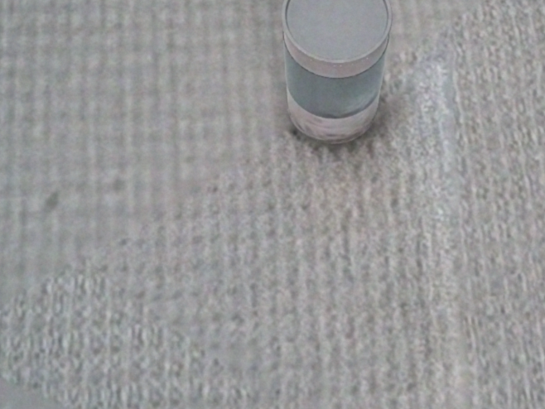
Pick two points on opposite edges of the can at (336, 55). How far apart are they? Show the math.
Physical span ≈ 4.0 cm
Opposite edges: (284, 55), (385, 55)
Apparent span = 385 − 284 = 101 px
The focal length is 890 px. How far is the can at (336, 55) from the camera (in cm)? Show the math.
Distance = focal length × physical span ÷ apparent span = 890 × 4.0 ÷ 101 = 35.2 cm
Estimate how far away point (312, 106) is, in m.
0.362
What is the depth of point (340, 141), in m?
0.390
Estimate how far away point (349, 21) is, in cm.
33.3
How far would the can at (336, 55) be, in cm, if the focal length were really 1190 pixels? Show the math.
Distance = focal length × physical span ÷ apparent span = 1190 × 4.0 ÷ 101 = 47.1 cm
